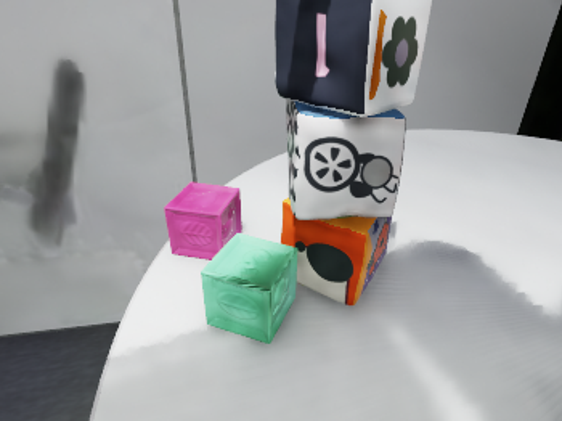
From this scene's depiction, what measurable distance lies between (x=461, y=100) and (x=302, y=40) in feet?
3.11

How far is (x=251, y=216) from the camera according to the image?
0.44 metres

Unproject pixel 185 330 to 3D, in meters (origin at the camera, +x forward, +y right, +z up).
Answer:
(0.294, -0.068, -0.091)

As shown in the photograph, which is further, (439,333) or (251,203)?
(251,203)

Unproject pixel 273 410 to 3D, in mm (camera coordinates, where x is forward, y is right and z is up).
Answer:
(237, -1, -126)

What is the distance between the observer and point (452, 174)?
1.806 feet

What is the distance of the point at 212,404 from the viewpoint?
24.2cm

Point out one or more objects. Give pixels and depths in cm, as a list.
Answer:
- pink cube (211, 217): 34.3 cm
- mint green cube (241, 288): 26.7 cm
- square plush toy (336, 180): 26.2 cm

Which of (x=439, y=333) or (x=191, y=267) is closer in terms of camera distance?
(x=439, y=333)

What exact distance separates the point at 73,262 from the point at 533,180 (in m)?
1.16

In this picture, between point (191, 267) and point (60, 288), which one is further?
point (60, 288)

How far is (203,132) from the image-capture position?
0.97 m

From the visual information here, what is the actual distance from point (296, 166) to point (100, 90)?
80.1 centimetres

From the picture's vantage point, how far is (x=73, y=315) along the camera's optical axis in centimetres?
122.6

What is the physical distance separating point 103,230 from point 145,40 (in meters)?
0.52

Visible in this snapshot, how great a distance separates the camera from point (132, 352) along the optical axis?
0.910 feet

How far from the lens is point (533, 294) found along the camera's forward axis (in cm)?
32.1

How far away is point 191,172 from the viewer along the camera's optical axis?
103.0cm
